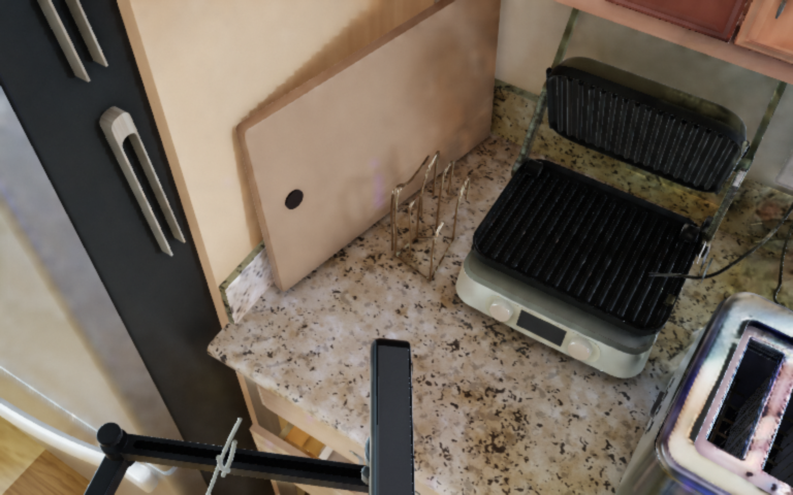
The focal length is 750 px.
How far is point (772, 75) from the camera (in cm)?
71.1
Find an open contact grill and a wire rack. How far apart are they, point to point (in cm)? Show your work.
Open contact grill: at (578, 249), depth ≈ 107.1 cm
Wire rack: at (395, 241), depth ≈ 113.5 cm
Offset across the image ≈ 26.2 cm
Depth offset = 113.5 - 107.1 = 6.4 cm
Total distance = sqrt(offset across the image^2 + depth offset^2) = sqrt(26.2^2 + 6.4^2) = 27.0 cm
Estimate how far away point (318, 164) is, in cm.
101.4
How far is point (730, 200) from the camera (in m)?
1.05
